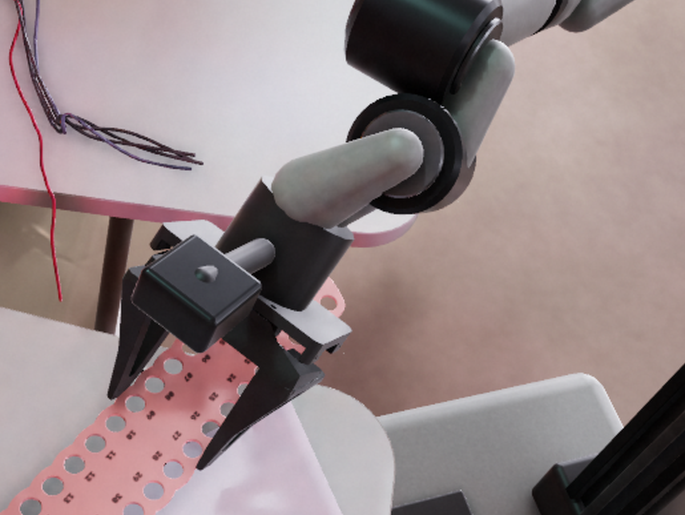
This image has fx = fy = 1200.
Tell me the distance between the camera and pixel (232, 0).

Maybe 0.89 m.

Tell me the distance between the camera and pixel (499, 324).

Maybe 1.93 m.

Tell me the distance between the camera and pixel (620, 206).

Maybe 2.15 m.

Tell me the distance between the camera and pixel (644, 233).

Maybe 2.13 m.

Tell me the distance between the camera and pixel (596, 113).

Maybe 2.27 m.

Tell me the distance between the camera and pixel (226, 76).

Maybe 0.84 m.

